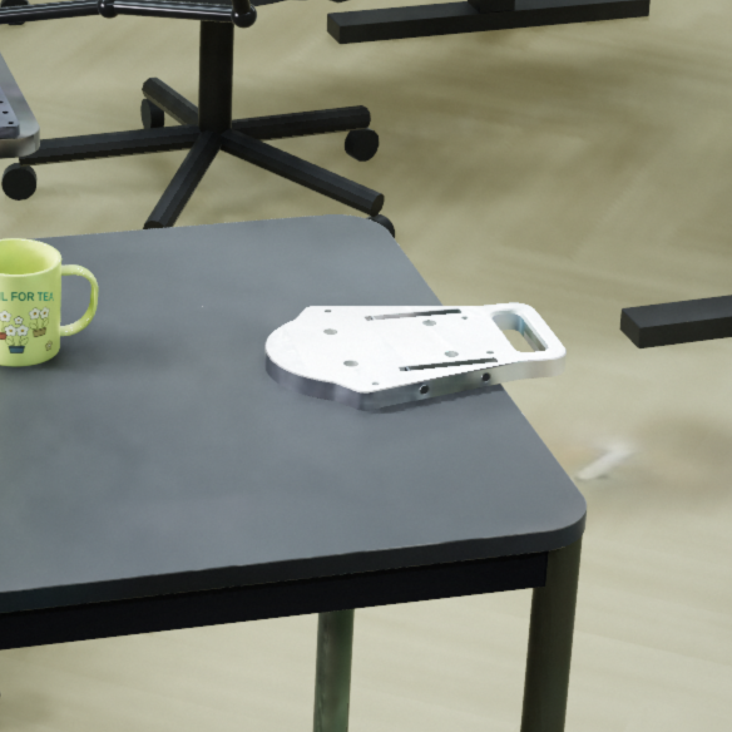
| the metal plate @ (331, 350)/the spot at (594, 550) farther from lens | the spot at (594, 550) |
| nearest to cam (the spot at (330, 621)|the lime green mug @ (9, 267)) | the lime green mug @ (9, 267) |
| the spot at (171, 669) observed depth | 13.1 ft |
